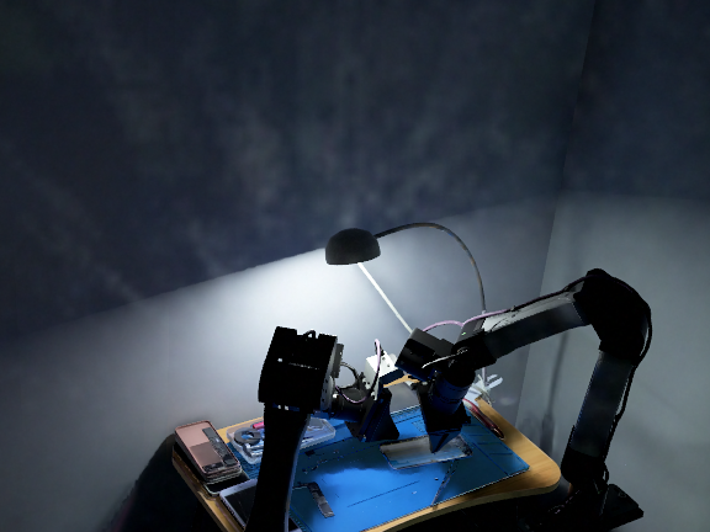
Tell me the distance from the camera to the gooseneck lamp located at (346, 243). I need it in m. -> About 1.97 m.
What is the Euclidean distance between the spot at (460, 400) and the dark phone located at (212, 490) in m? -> Somewhere around 0.43 m.
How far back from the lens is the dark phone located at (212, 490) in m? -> Close to 2.06 m.
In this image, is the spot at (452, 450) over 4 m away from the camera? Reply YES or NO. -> NO.
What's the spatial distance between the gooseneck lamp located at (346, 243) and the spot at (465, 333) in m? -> Best guess: 0.24 m.
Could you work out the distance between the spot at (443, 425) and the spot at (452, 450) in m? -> Close to 0.13 m.
